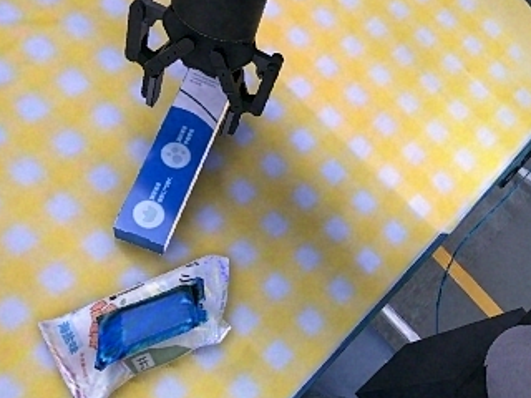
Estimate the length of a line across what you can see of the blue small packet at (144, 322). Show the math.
Real size ≈ 10.8 cm
Edges: (98, 344), (205, 295)
Size in the image = √((205 − 98)² + (344 − 295)²) = 118 px
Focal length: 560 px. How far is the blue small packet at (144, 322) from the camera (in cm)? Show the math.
Distance from the camera = focal length × real size / size in the image = 560 × 10.8 / 118 = 51.3 cm
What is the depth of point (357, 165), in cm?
70.9
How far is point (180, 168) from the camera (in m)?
0.59
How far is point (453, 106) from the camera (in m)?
0.78
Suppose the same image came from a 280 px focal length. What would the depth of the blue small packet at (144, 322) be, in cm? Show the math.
Distance from the camera = focal length × real size / size in the image = 280 × 10.8 / 118 = 25.6 cm
